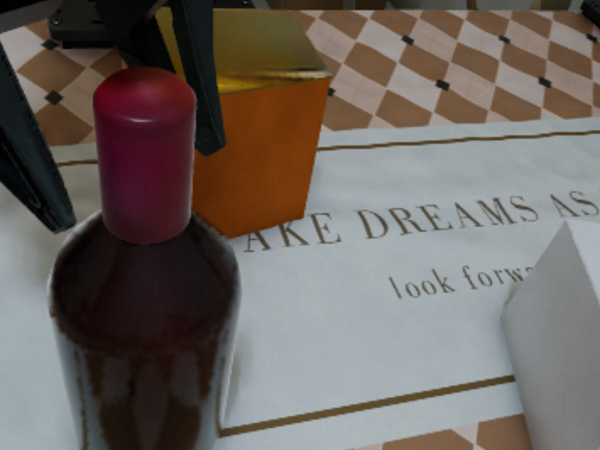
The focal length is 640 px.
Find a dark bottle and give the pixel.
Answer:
[178, 325]

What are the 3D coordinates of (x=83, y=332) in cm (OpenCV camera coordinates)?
(-7.9, 3.9, 22.8)

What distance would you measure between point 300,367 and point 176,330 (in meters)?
0.161

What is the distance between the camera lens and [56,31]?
54.9cm

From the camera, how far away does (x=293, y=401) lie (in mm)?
362

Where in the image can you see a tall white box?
(580, 364)

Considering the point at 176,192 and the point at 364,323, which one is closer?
the point at 176,192

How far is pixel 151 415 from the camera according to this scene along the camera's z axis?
261 millimetres

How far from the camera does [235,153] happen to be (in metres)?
0.388

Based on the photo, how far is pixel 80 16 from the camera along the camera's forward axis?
1.878 feet

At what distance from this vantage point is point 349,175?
515 mm

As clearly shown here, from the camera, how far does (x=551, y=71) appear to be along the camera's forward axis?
692mm

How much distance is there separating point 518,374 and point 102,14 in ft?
1.024

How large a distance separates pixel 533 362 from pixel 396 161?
8.39 inches

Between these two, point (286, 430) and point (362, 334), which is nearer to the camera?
point (286, 430)

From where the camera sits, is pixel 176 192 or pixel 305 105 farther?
pixel 305 105

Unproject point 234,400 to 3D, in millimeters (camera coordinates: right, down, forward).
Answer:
(-37, 98, 356)

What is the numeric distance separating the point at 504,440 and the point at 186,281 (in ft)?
0.767

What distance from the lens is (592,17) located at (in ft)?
2.574
